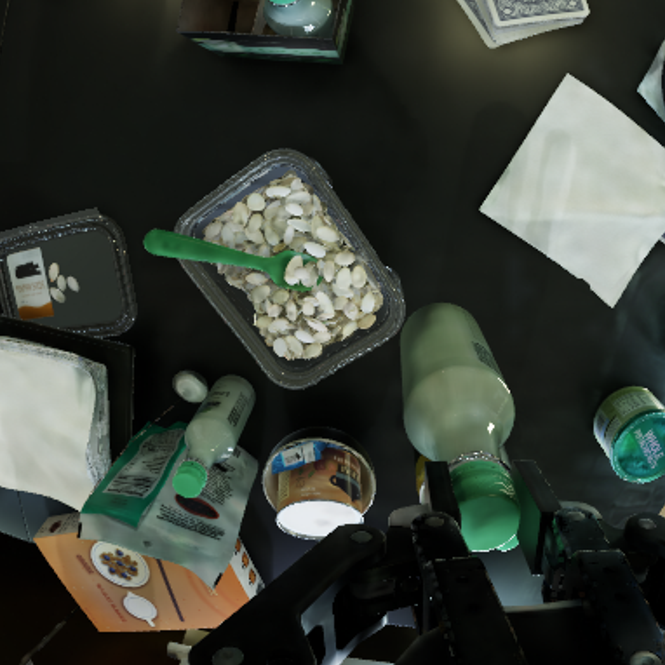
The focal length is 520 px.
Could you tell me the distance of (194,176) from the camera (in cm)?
47.0

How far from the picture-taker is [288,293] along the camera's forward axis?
45.4cm

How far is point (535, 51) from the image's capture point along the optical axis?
402mm

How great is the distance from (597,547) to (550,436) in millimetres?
469

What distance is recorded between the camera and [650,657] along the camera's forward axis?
6.1cm

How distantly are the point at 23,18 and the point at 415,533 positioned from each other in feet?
1.966

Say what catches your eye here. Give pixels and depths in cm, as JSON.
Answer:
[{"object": "teal lid", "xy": [653, 432], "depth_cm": 44.9}, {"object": "paper", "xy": [591, 221], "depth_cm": 44.3}]

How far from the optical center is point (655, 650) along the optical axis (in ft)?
0.206

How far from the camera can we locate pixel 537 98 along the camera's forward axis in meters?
0.417

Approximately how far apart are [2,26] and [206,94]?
263mm

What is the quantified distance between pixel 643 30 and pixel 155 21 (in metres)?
0.449

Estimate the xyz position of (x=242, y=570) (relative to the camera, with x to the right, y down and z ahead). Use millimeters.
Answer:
(-116, 292, 596)

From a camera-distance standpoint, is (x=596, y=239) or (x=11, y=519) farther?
(x=11, y=519)

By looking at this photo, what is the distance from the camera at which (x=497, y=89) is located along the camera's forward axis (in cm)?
41.9

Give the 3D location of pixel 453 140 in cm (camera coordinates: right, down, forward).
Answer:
(10.4, -17.5, 43.9)

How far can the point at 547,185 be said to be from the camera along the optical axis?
0.440 metres

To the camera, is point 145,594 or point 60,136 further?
point 145,594
